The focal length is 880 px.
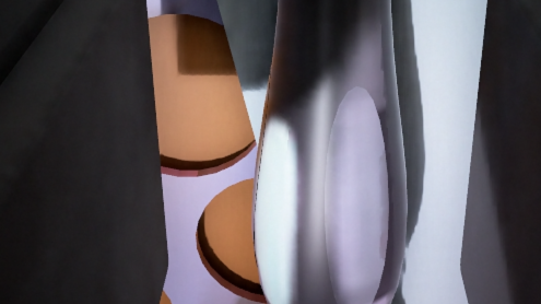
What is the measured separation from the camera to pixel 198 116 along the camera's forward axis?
9.5cm

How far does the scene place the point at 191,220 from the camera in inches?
3.88

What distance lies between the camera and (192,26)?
0.295 ft

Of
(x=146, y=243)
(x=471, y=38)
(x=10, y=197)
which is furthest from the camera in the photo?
(x=471, y=38)

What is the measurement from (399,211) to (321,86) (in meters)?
0.02

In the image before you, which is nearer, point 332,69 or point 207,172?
point 332,69

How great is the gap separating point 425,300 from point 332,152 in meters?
0.03

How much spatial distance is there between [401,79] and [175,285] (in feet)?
0.12

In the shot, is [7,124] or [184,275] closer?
[7,124]

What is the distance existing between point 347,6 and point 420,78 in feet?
0.06

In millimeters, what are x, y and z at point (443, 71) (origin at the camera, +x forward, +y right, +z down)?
(87, 17, -8)

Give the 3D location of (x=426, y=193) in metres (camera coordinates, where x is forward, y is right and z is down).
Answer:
(0.094, 0.017, 0.004)

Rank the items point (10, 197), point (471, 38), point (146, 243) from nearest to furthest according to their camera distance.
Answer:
point (10, 197) < point (146, 243) < point (471, 38)

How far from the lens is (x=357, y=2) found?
0.07 metres

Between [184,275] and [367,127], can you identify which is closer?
[367,127]

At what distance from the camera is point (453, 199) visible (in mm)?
95

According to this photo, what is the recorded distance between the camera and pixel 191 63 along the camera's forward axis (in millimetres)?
92

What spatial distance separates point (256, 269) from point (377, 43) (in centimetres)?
3.8

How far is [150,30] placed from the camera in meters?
0.09

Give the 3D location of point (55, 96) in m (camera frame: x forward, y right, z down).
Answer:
(0.041, -0.010, -0.003)

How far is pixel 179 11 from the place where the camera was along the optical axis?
87mm

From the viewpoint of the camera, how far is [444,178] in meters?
0.09

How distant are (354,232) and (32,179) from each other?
0.05 m
